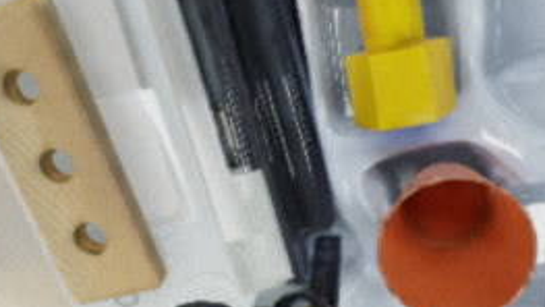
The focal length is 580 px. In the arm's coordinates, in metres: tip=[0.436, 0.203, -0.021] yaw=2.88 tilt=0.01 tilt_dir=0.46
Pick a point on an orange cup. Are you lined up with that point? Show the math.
Orange cup: at (456, 216)
Going straight down, the gripper lands at: (427, 219)
Offset right in the image ≈ 0.010 m
Offset up in the image ≈ 0.002 m
Image right, in the arm's axes = (cos(yaw), sin(yaw)) = (cos(2.88), sin(2.88)) = (-0.966, 0.259)
Image up, in the arm's axes = (-sin(yaw), cos(yaw)) = (-0.259, -0.966)
Move = offset right × image right + offset up × image up = 0.010 × (-0.966, 0.259) + 0.002 × (-0.259, -0.966) = (-0.010, 0.001) m
Target = tip + move = (0.436, 0.203) + (-0.010, 0.001) = (0.426, 0.204) m
Distance to move = √((-0.010)² + 0.001²) = 0.010 m
Lined up (within 0.02 m)? 0.010 < 0.02, so yes
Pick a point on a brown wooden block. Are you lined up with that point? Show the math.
Brown wooden block: at (25, 146)
Going straight down, the gripper lands at: (427, 219)
Offset right in the image ≈ -0.146 m
Offset up in the image ≈ 0.020 m
Image right, in the arm's axes = (cos(yaw), sin(yaw)) = (cos(2.88), sin(2.88)) = (-0.966, 0.259)
Image up, in the arm's axes = (-sin(yaw), cos(yaw)) = (-0.259, -0.966)
Move = offset right × image right + offset up × image up = -0.146 × (-0.966, 0.259) + 0.020 × (-0.259, -0.966) = (0.136, -0.057) m
Target = tip + move = (0.436, 0.203) + (0.136, -0.057) = (0.572, 0.146) m
Distance to move = √(0.136² + (-0.057)²) = 0.147 m
Lined up (within 0.02 m)? 0.147 ≥ 0.02, so no
